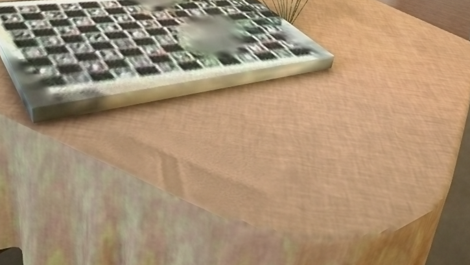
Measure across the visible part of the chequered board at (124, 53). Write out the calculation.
Actual size ≈ 29.5 cm
Edges: (4, 63), (312, 39)
Size in pixels = √((312 - 4)² + (63 - 39)²) = 309 px
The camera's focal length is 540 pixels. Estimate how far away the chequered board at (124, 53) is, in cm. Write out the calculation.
Depth = focal length · actual size / size in pixels = 540 · 29.5 / 309 = 51.6 cm
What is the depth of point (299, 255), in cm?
35.6
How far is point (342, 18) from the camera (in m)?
0.663
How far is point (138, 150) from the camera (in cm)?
39.6
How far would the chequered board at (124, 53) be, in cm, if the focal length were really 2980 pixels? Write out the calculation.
Depth = focal length · actual size / size in pixels = 2980 · 29.5 / 309 = 284.5 cm
